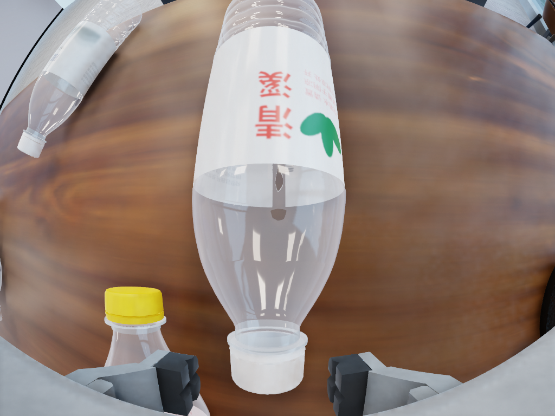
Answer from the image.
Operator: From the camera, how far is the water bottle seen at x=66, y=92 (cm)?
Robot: 15.3 cm
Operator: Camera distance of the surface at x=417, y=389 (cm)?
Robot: 3.8 cm
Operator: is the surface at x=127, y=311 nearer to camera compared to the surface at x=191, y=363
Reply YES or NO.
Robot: NO
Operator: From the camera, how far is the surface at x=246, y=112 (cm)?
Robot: 7.5 cm
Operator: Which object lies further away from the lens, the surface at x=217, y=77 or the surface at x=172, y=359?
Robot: the surface at x=217, y=77
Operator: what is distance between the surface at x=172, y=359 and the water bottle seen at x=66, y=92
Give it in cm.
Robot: 25.5 cm
